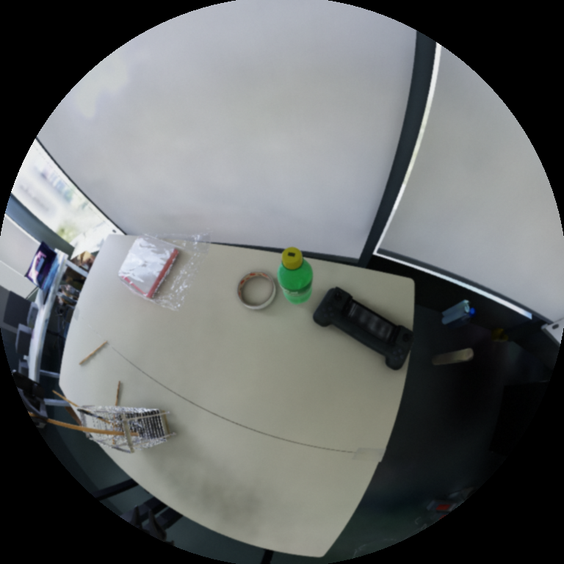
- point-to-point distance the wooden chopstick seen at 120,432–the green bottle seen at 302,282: 446 mm
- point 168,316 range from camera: 446 mm
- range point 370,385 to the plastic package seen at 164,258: 596 mm
